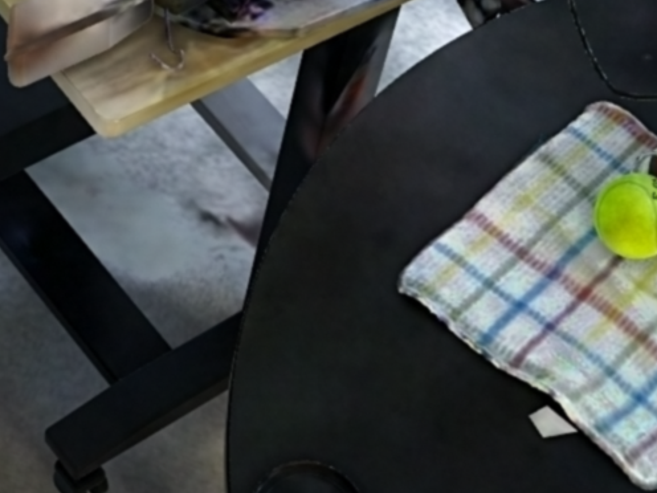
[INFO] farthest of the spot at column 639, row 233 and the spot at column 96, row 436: spot at column 96, row 436
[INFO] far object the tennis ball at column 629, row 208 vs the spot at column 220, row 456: spot at column 220, row 456
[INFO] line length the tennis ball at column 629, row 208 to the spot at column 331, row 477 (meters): 0.32
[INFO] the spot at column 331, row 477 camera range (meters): 1.30
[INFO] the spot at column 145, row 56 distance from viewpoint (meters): 1.53
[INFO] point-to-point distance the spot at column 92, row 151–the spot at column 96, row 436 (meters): 0.48
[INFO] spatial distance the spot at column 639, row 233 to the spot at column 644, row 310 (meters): 0.06
